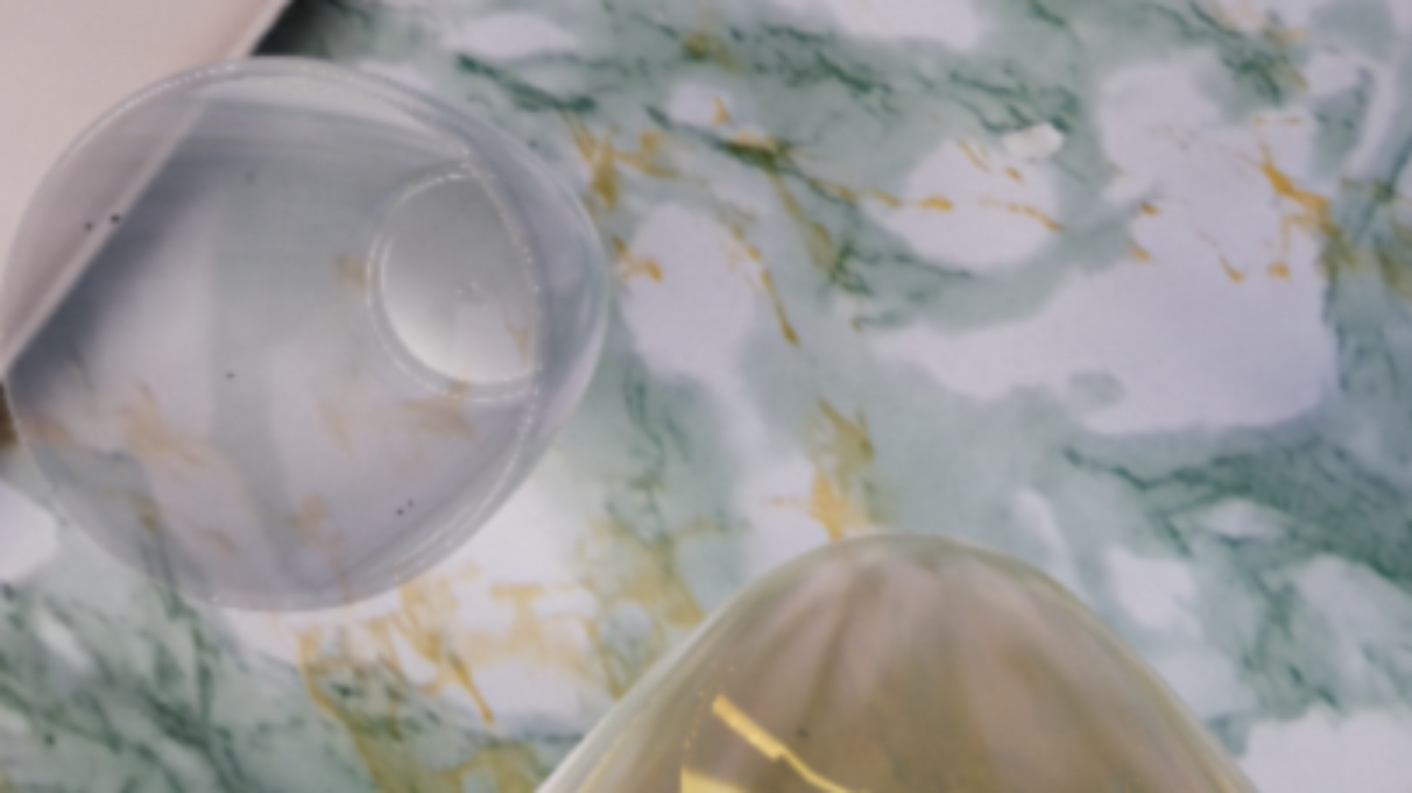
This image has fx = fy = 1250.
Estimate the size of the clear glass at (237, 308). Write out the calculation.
Actual span ≈ 7.5 cm
Endpoints: (28, 204), (541, 460)
Apparent span = √((541 - 28)² + (460 - 204)²) = 573 px
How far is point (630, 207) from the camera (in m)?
0.242
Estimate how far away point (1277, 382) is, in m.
0.240
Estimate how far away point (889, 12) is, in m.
0.239
